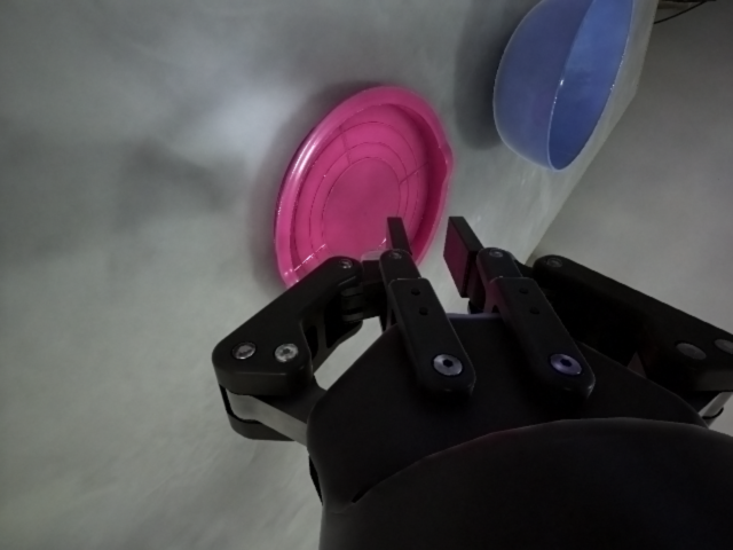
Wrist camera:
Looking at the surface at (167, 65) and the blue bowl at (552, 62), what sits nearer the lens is the surface at (167, 65).
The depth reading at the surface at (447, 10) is ten inches.
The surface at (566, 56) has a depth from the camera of ten inches.
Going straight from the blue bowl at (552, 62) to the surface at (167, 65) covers ten inches.
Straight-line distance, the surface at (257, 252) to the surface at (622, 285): seven inches.
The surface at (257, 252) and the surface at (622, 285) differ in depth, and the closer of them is the surface at (622, 285).
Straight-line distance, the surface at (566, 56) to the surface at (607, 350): nine inches.
